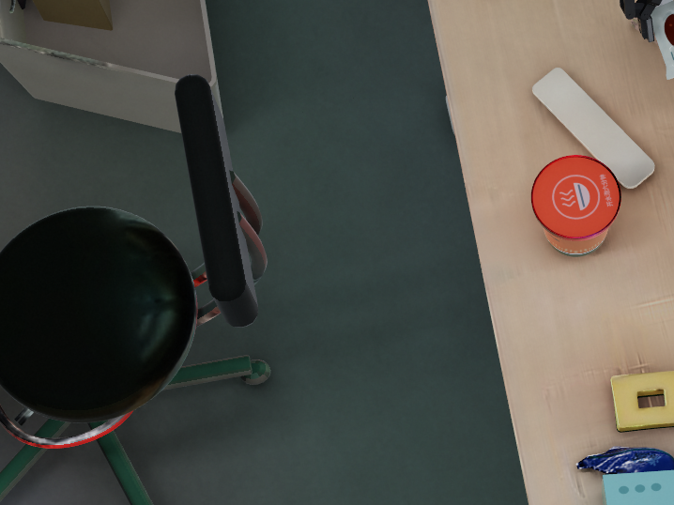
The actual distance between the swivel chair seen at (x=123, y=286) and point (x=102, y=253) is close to 0.06 meters.
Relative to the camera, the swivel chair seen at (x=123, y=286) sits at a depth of 2.76 meters.
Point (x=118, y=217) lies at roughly 2.79 meters from the camera.
